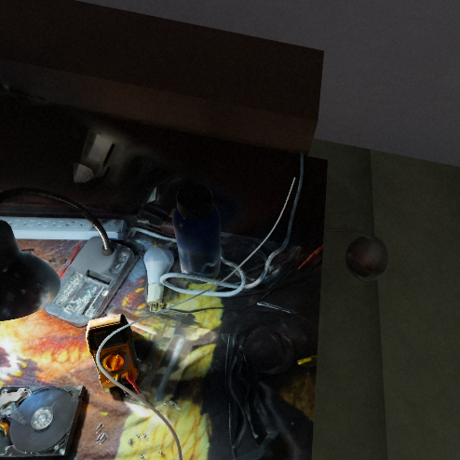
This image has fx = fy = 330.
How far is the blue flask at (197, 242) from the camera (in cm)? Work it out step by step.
Actual span: about 8.1 cm
Opposite edges: (177, 244), (220, 241)
Span in the image = sqrt((220 - 177)^2 + (244 - 241)^2) = 43 px
Depth = focal length * actual span / span in the image = 330 * 8.1 / 43 = 62.2 cm
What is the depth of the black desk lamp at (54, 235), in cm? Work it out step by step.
Actual span: about 18.5 cm
Opposite edges: (42, 310), (61, 194)
Span in the image = sqrt((61 - 42)^2 + (310 - 194)^2) = 118 px
Depth = focal length * actual span / span in the image = 330 * 18.5 / 118 = 51.7 cm
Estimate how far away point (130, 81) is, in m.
0.948
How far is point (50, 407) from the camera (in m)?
0.561
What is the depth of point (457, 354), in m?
1.479
